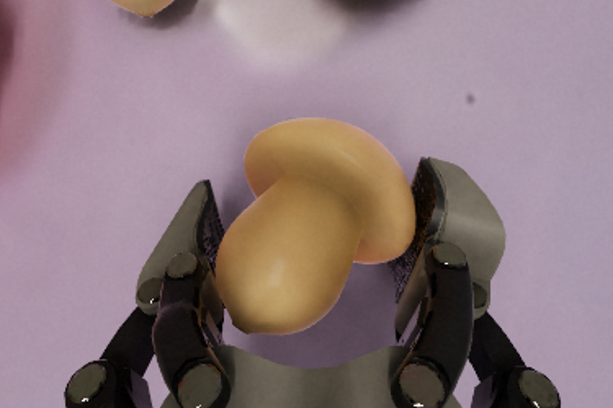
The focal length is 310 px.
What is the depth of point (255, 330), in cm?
8.9
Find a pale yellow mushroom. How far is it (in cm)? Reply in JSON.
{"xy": [358, 199], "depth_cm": 9.7}
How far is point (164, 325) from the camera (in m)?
0.07
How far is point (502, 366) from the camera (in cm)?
7.9
